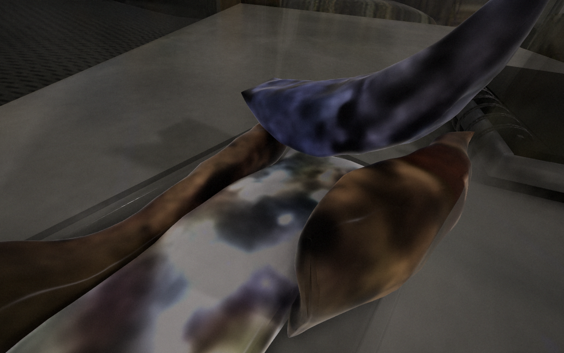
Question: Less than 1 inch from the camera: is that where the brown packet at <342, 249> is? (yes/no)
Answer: No

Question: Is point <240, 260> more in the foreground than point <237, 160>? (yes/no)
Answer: Yes

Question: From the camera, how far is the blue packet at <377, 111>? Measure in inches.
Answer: Approx. 2.6 inches

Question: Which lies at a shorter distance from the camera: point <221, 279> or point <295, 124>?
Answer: Point <221, 279>

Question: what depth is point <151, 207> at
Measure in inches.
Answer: Approx. 2.8 inches

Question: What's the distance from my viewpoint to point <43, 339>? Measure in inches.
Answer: Approx. 1.7 inches

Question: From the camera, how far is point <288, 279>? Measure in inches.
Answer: Approx. 2.2 inches

